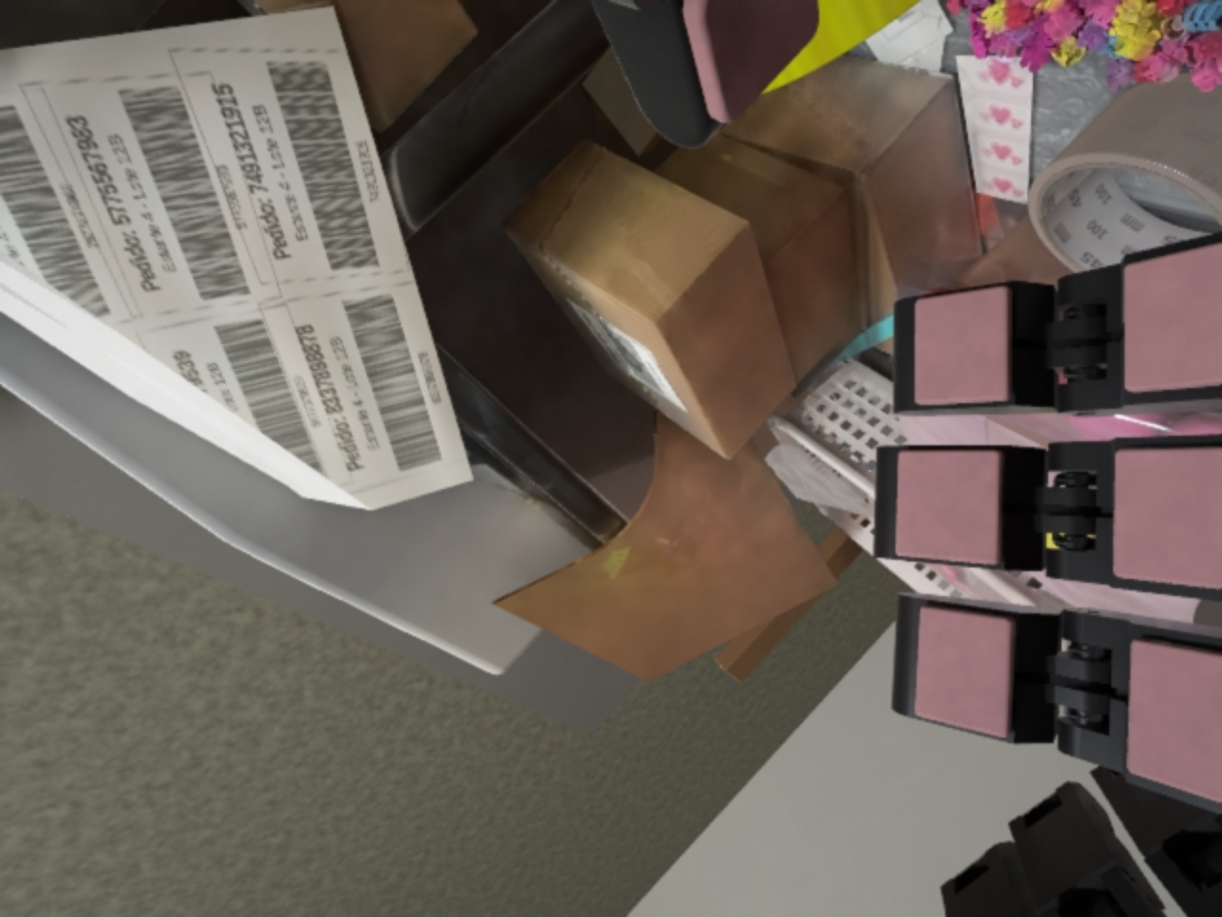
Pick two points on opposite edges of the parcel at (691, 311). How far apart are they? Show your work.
Physical span ~ 19.9 cm
Edge pixels: (551, 171), (782, 402)
Span in pixels = sqrt((782 - 551)**2 + (402 - 171)**2) = 327 px
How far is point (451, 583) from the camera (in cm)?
45.9
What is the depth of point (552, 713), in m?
1.126
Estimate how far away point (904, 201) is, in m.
0.388
